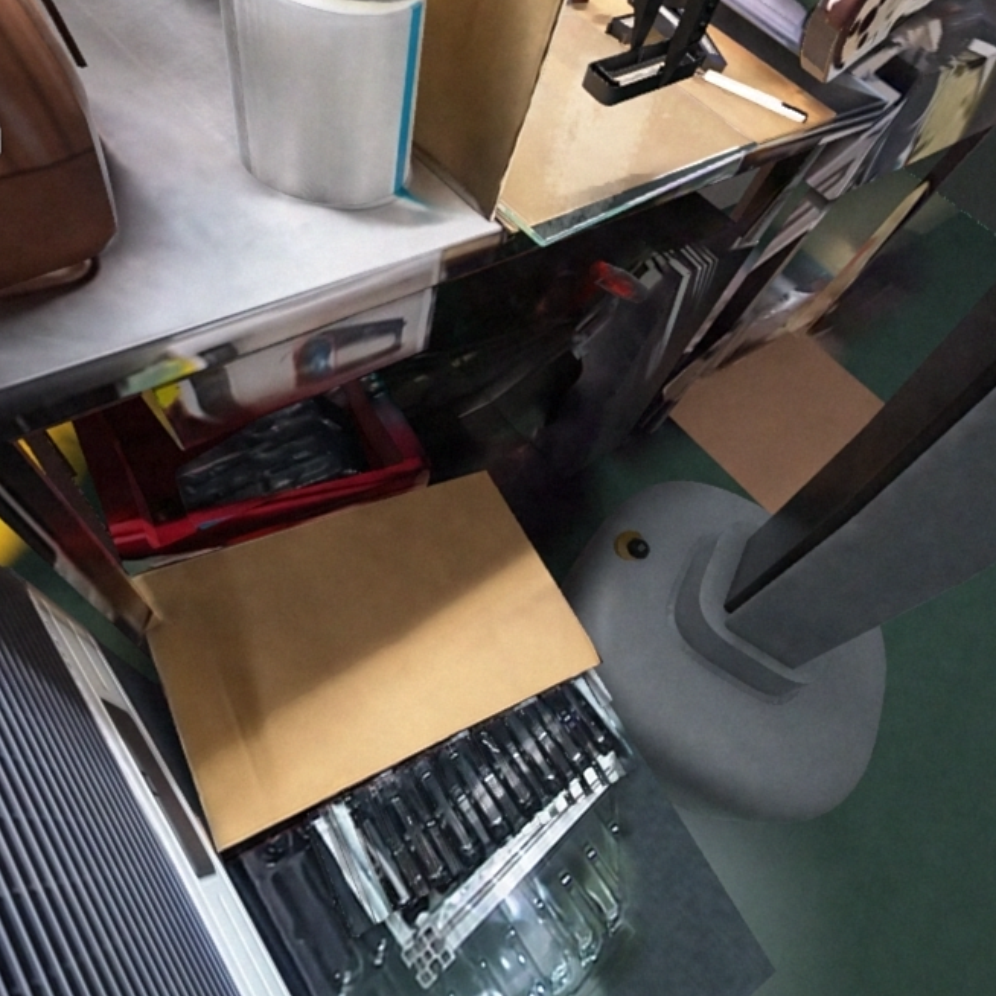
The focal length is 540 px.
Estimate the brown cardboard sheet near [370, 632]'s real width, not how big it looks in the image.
33.1 cm.

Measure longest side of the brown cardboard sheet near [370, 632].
49.3 cm.

